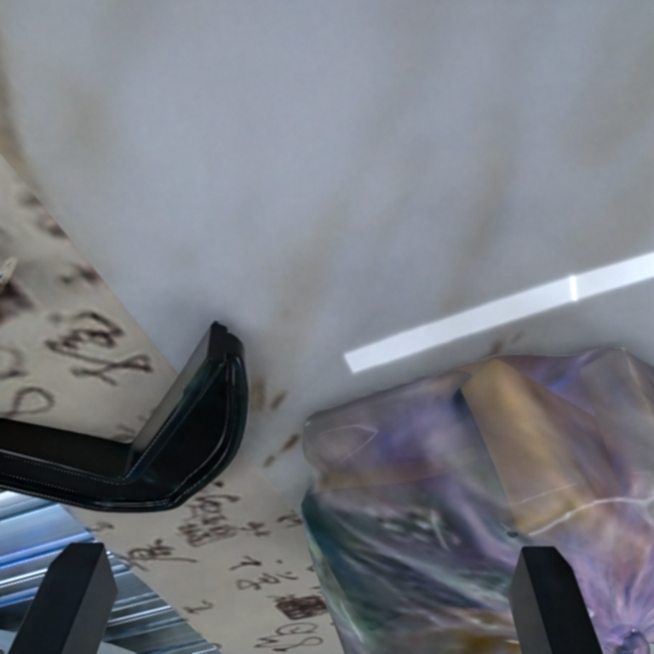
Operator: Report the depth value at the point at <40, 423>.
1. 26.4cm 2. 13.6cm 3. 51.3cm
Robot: 1
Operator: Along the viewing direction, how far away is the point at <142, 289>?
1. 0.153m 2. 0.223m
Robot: 2
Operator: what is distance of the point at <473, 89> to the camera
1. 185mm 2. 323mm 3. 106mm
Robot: 1
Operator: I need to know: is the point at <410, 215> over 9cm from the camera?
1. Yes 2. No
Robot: 1
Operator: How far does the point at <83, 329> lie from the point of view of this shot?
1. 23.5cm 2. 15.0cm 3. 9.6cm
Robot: 1
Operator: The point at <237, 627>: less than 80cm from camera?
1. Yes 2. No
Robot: 1
